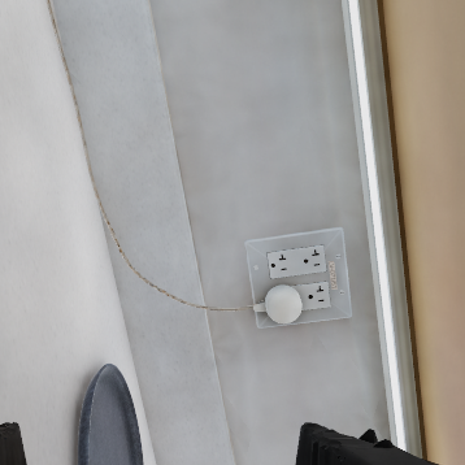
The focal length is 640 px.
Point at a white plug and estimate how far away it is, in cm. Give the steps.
Position in the image: (281, 312)
Opposite edges: (267, 292), (294, 320)
Size in pixels = √((294 − 267)² + (320 − 292)²) = 39 px
Physical size ≈ 4.5 cm
Depth = focal length × physical size ÷ size in pixels = 640 × 4.5 ÷ 39 = 73.8 cm
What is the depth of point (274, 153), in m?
0.733
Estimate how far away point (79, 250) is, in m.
0.654
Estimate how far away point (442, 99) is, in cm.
46.5
